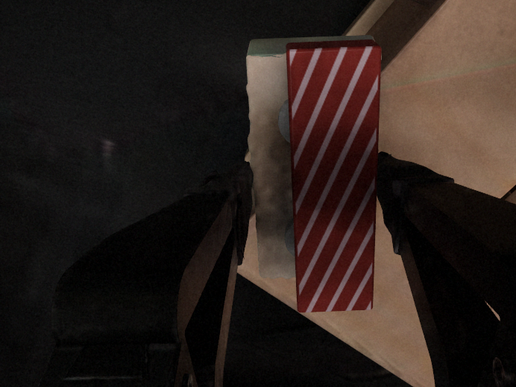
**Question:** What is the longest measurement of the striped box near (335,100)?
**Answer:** ~0.076 m.

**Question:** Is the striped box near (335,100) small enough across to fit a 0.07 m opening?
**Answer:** Yes.

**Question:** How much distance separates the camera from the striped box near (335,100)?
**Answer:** ~0.116 m.

